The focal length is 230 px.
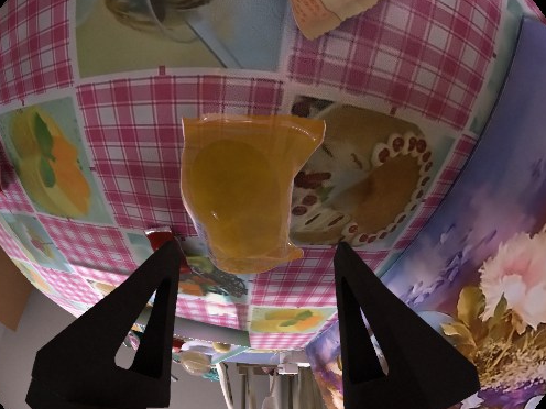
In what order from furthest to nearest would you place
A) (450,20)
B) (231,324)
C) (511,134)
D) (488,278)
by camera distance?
(231,324)
(488,278)
(511,134)
(450,20)

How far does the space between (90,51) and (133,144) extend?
6.6 centimetres

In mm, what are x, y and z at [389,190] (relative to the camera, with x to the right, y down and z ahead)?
(82, -10, 149)

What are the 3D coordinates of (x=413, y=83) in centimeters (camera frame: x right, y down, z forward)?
(7.8, -6.7, 9.9)

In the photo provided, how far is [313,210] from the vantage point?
161mm

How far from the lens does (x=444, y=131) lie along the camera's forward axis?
0.115 metres

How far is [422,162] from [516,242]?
0.093 meters

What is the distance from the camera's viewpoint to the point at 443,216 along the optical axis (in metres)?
0.155

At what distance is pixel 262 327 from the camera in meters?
0.327

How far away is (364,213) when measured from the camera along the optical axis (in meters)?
0.164

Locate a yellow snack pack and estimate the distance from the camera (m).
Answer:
[221,177], 0.085 m

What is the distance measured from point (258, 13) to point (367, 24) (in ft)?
0.172

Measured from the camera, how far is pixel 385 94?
105 mm

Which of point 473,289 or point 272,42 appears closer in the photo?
point 272,42

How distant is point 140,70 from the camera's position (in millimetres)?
92

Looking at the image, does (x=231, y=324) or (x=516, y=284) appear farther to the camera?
(x=231, y=324)

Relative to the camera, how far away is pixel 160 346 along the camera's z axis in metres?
0.077

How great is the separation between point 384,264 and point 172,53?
0.251 m
